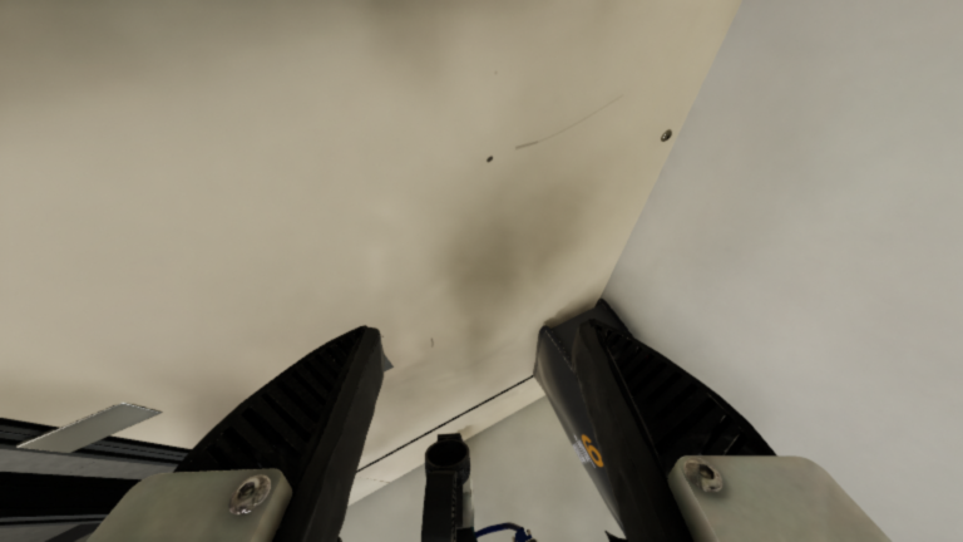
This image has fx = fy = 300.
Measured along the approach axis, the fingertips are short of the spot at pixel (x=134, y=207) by 56 mm.
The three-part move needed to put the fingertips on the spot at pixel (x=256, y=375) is 218 mm to the left, 145 mm down and 105 mm forward.
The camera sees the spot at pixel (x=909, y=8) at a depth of 174 mm.
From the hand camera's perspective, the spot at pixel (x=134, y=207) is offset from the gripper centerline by 40 mm up.
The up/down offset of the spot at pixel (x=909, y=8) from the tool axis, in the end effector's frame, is 133 mm up.
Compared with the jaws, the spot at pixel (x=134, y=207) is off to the left.
